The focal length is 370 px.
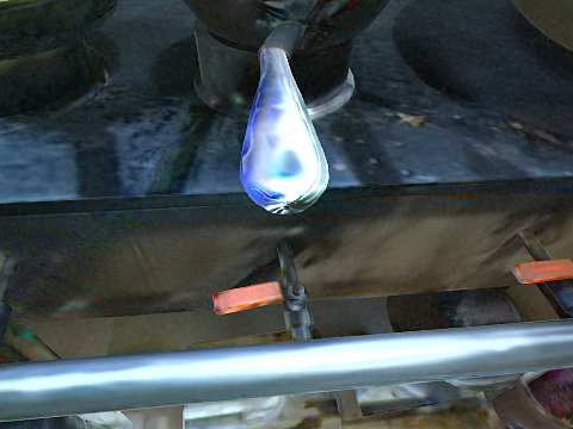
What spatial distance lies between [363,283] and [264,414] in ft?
1.170

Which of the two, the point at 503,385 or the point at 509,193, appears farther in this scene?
the point at 503,385

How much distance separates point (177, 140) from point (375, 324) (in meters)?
0.735

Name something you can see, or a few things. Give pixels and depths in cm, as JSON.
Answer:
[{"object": "gas lever", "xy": [544, 267], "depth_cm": 31.5}, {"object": "long metal rod", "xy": [547, 344], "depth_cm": 29.2}]

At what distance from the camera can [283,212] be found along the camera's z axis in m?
0.156

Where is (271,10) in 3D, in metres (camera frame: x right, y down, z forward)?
(-0.012, -0.155, 0.281)

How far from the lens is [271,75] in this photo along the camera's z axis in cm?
20.5

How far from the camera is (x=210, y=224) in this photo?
0.329m

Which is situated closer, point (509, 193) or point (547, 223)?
point (509, 193)

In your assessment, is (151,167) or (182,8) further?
(182,8)

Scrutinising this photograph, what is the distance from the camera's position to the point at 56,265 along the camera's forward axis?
34.8 cm

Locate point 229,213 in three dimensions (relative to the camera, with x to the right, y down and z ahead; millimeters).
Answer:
(-49, -1, 321)

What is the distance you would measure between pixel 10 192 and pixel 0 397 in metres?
0.151

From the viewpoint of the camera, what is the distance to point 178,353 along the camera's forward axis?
276mm

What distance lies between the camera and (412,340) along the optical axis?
0.949 feet

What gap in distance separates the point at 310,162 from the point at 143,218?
0.676 feet

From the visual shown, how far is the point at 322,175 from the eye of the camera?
156 mm

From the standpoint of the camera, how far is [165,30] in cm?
51.2
